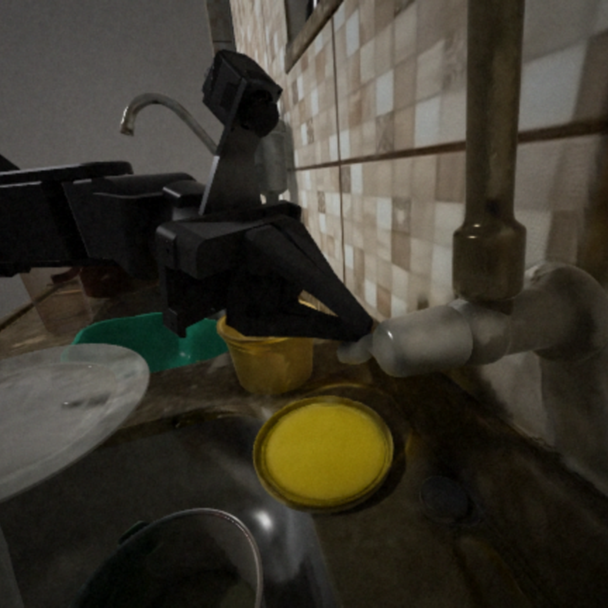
> will need to grip the dark grey bottle cap, how wide is it
Use mm. Digits only.
32
> What's the minimum gripper opening that fits around the yellow tub lid? Use mm. Digits only.
116
> From where the camera stands, is the dark grey bottle cap or the tap lever closer?
tap lever
